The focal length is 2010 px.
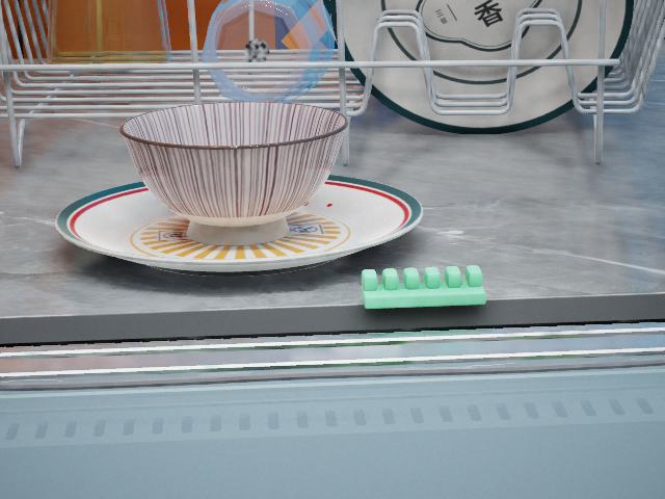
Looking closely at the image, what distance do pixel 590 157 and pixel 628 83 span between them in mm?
84

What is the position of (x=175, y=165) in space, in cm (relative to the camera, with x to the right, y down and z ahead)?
(-7.3, -3.9, 94.0)

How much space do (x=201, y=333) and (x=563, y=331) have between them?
6.32 inches

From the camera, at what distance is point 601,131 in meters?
1.148

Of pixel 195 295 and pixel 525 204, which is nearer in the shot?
pixel 195 295

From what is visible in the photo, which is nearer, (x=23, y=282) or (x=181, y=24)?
(x=23, y=282)

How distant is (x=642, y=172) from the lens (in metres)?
1.142

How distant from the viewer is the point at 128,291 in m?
0.927

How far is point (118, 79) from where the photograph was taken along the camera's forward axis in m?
1.316

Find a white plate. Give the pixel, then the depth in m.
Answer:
(321,237), 0.984 m

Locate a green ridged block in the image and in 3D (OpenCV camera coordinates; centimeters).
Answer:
[456, 291], at (5.5, 1.9, 89.3)

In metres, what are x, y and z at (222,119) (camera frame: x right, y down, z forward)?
(-0.056, -0.067, 1.031)

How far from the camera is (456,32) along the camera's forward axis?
1224 millimetres

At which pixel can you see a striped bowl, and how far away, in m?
(232, 147), 0.928 m

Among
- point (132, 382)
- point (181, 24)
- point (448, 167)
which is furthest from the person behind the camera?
point (181, 24)

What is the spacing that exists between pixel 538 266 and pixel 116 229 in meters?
0.213

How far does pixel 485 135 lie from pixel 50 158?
26.8 centimetres

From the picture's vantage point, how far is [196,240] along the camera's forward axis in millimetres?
979

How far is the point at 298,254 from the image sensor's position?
3.139 ft

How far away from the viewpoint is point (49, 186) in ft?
3.737

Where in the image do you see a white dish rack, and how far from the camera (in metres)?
(644,12), 1.257 metres
